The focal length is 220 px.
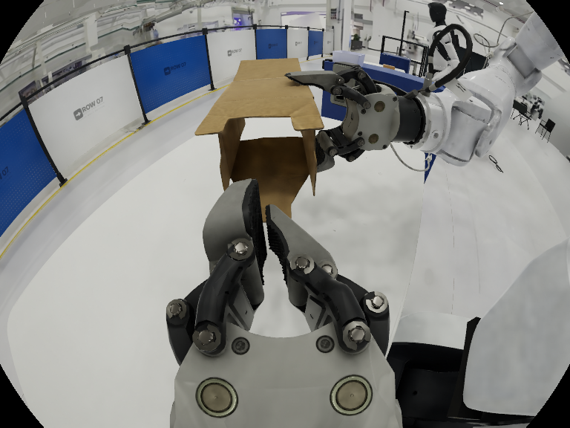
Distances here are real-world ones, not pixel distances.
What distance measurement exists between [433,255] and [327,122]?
40.88 inches

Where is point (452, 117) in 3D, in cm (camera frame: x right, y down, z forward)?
(21.6, -12.4, 21.1)

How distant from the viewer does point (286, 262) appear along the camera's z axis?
92 mm

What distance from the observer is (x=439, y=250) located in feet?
3.67

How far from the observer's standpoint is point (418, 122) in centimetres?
20.2

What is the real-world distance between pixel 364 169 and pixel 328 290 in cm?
42.2

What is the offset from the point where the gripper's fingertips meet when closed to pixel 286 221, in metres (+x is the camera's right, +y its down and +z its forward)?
(0.012, 0.009, -0.022)

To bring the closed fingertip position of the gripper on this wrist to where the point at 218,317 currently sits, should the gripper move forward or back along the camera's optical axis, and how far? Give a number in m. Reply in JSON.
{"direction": "back", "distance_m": 0.069}

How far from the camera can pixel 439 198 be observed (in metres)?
1.44

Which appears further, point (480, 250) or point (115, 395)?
point (480, 250)

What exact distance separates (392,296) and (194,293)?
256 mm

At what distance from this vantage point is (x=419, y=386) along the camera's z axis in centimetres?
47.1

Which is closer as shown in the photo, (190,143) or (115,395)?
(115,395)

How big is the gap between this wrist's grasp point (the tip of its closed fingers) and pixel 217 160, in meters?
0.39

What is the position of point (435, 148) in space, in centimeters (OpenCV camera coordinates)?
(18.5, -8.0, 22.2)

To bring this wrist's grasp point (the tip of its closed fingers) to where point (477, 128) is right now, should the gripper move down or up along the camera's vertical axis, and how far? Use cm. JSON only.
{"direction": "up", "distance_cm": 10.4}

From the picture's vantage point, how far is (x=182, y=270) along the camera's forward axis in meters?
0.28

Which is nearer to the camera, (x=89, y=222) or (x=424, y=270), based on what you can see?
(x=89, y=222)

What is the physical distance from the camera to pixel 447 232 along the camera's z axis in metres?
1.21

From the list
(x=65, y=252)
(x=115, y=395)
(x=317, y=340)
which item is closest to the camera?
(x=317, y=340)

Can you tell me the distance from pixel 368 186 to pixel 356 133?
204 millimetres

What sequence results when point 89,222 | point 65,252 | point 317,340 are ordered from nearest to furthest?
1. point 317,340
2. point 65,252
3. point 89,222

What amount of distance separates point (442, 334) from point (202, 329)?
76.9 centimetres

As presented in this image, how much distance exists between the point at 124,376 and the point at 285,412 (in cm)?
27.9

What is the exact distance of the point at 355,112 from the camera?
0.692ft

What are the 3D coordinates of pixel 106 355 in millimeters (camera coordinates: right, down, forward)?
(-239, 189, 185)

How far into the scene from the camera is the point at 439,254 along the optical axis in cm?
110.2
